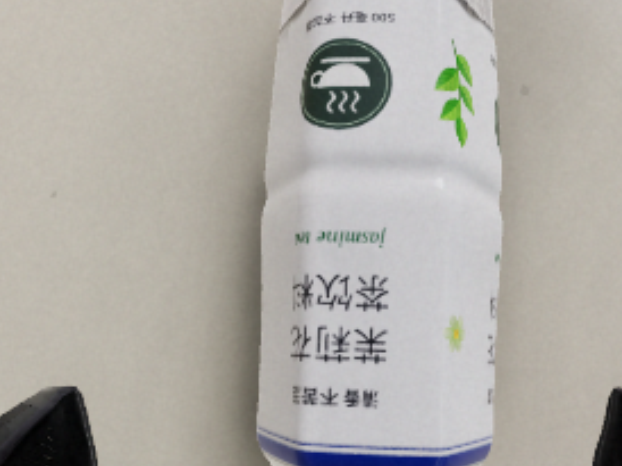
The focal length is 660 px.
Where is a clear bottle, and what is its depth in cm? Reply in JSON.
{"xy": [355, 417], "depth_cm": 15.1}
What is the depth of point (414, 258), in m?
0.151
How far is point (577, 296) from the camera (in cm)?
20.9
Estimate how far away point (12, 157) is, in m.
0.219
